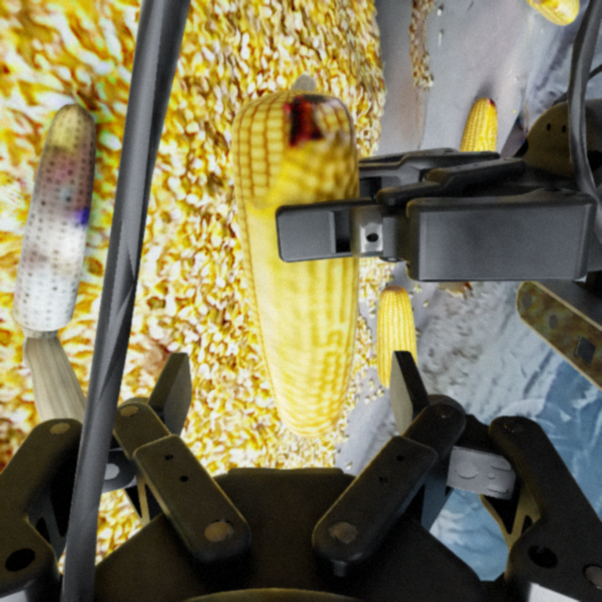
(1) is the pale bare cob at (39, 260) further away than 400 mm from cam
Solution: nope
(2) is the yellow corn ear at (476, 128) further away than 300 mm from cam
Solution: yep
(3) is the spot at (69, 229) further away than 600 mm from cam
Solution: nope
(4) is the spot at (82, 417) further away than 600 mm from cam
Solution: nope
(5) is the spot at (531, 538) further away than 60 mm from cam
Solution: yep
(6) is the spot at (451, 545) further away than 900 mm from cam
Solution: nope
